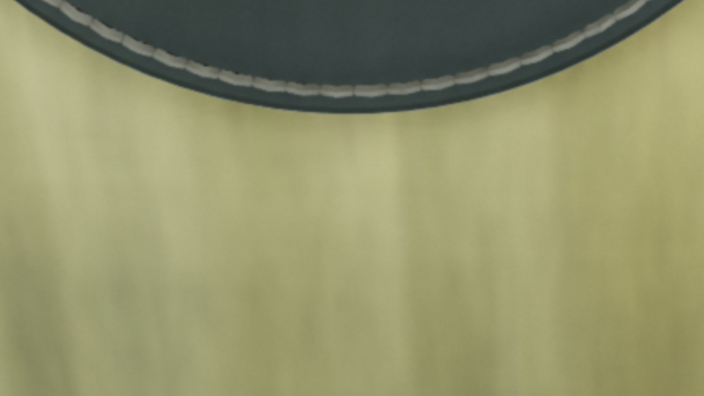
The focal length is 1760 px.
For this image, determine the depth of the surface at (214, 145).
19.2cm
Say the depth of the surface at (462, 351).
20.3cm
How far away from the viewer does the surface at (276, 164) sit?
19.3cm
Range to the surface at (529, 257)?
19.7cm
